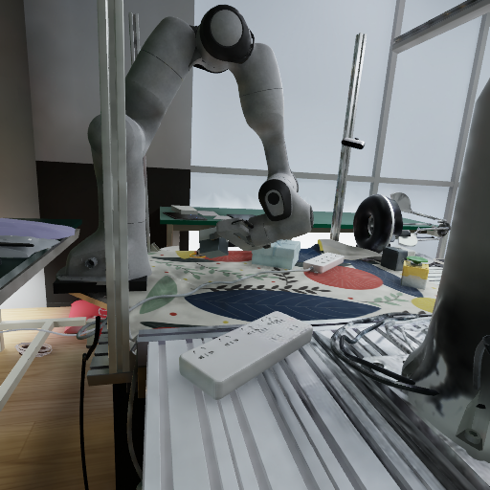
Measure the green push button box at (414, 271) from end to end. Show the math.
True size ≈ 9.5 cm
Edges: (412, 286), (418, 256)
Apparent size = √((418 − 412)² + (286 − 256)²) = 31 px
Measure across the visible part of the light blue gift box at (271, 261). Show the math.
True size ≈ 16.5 cm
Edges: (251, 262), (297, 261)
Apparent size = √((297 − 251)² + (262 − 261)²) = 46 px
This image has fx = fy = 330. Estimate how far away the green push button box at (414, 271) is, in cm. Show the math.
Depth = focal length × true size ÷ apparent size = 330 × 9.5 ÷ 31 = 101.1 cm
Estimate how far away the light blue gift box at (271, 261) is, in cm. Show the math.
Depth = focal length × true size ÷ apparent size = 330 × 16.5 ÷ 46 = 118.4 cm
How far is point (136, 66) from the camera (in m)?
0.735
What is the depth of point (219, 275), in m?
1.042
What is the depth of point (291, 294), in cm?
91.7
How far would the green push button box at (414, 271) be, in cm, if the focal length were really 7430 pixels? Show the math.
Depth = focal length × true size ÷ apparent size = 7430 × 9.5 ÷ 31 = 2276.9 cm
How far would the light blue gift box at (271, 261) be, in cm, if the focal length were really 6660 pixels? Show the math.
Depth = focal length × true size ÷ apparent size = 6660 × 16.5 ÷ 46 = 2388.9 cm
